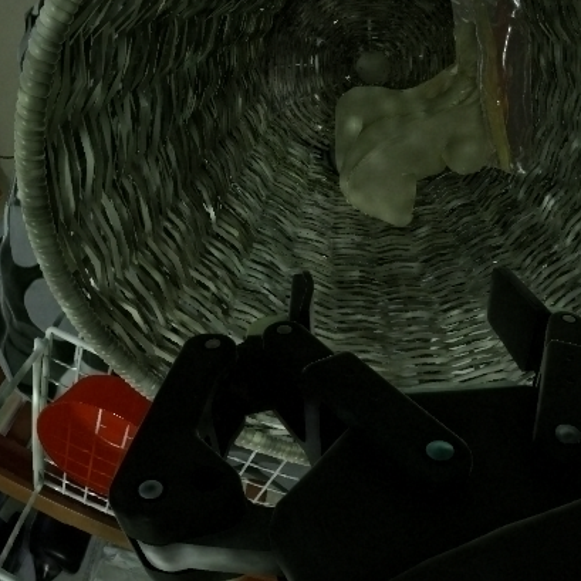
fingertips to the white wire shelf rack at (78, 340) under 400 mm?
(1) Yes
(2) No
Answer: 1
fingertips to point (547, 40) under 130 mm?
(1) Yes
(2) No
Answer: 2
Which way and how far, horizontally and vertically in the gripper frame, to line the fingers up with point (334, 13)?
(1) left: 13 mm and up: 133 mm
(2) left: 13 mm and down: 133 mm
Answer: 1
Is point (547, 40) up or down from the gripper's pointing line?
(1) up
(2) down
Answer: 1
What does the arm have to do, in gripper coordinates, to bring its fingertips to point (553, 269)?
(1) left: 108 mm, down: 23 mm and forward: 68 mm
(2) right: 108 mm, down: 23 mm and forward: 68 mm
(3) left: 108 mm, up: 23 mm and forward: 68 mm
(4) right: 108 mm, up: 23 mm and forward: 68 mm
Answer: 2
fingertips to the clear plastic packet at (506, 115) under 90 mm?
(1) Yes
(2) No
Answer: 2
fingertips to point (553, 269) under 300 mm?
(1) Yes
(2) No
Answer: 1
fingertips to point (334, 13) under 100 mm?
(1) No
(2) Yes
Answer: 1
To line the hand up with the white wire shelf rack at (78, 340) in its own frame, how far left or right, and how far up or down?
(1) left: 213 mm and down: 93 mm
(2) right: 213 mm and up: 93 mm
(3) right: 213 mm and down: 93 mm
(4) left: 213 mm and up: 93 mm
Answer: 1
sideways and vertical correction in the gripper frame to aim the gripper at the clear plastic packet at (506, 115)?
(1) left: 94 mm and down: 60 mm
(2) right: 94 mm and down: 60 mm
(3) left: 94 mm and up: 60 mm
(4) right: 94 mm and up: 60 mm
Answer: 4
